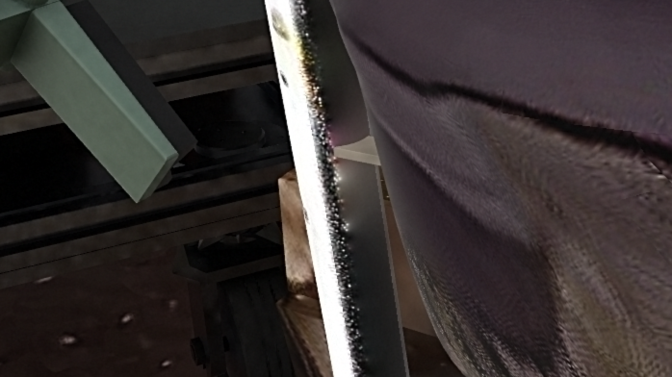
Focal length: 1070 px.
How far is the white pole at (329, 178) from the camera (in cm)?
28.7
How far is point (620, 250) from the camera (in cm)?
16.4
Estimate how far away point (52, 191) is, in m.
0.73
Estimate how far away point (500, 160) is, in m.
0.17
